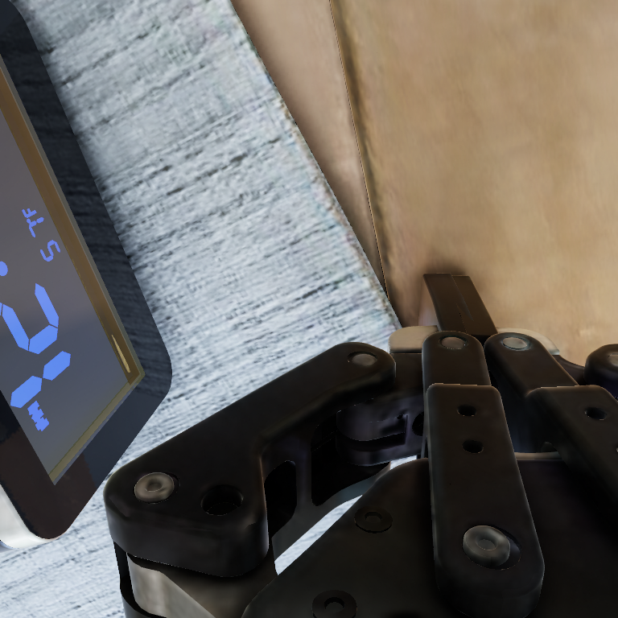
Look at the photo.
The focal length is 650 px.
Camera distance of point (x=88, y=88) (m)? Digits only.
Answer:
0.147
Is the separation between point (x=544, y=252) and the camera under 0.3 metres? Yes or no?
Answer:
yes
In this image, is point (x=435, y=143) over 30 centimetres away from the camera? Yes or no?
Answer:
no
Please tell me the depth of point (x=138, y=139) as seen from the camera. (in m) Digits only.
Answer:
0.152
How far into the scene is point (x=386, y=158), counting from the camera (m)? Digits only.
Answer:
0.155
